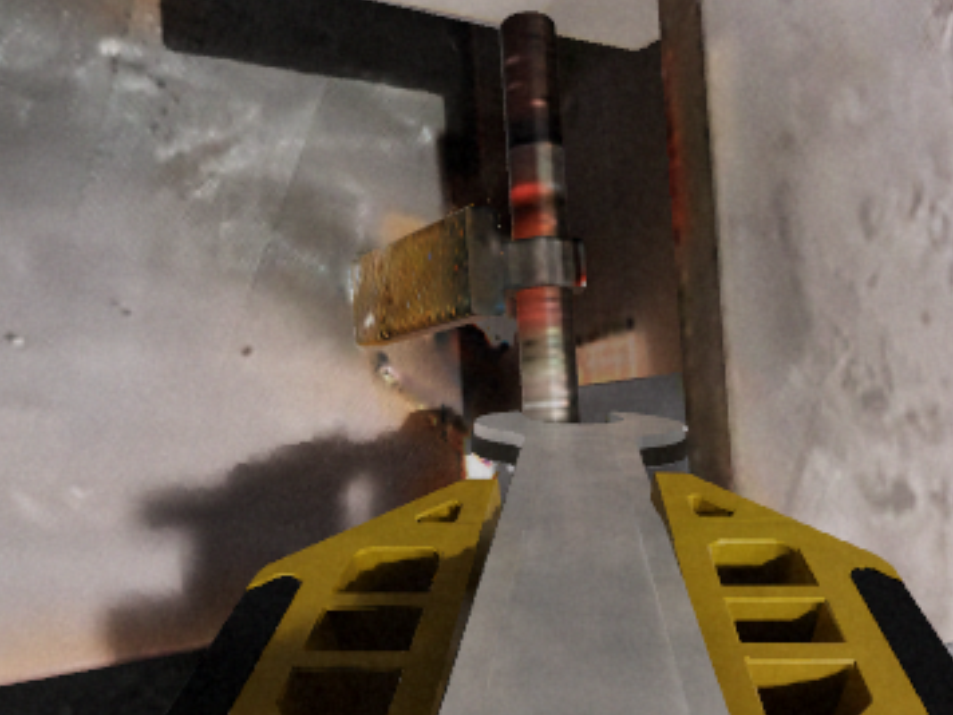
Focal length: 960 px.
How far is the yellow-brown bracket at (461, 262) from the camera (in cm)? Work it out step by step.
True span ≈ 3.0 cm
Endpoints: (449, 214), (477, 321)
Apparent span = √((477 − 449)² + (321 − 214)²) = 111 px
Distance = focal length × true span ÷ apparent span = 960 × 3.0 ÷ 111 = 25.9 cm
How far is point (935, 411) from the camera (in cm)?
21.7
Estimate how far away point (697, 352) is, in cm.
18.6
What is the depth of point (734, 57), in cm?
18.5
